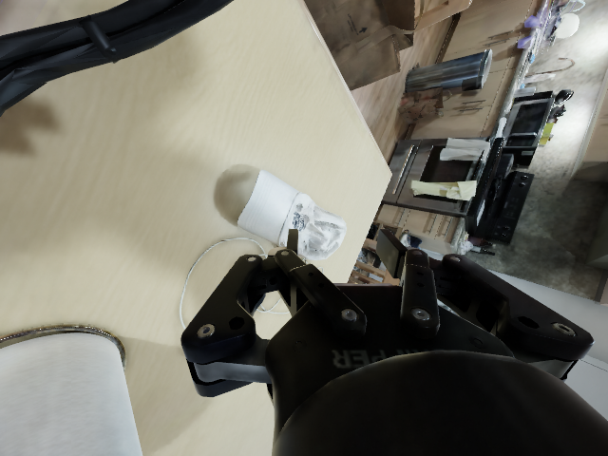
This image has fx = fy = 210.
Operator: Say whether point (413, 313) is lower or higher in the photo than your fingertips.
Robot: lower
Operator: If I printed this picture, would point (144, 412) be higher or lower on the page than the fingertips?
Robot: lower
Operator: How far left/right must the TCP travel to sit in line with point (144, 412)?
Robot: left by 27.8 centimeters
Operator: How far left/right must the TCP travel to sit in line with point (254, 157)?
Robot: left by 10.8 centimeters
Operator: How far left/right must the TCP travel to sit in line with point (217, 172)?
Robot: left by 15.5 centimeters
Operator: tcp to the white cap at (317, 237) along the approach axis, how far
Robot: 25.5 centimeters
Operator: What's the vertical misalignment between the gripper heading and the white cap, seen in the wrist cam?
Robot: down by 12.0 centimeters
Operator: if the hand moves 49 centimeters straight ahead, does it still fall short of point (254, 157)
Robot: no
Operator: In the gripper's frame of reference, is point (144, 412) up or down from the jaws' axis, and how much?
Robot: down by 32.2 centimeters
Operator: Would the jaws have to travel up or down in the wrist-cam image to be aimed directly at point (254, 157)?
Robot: up
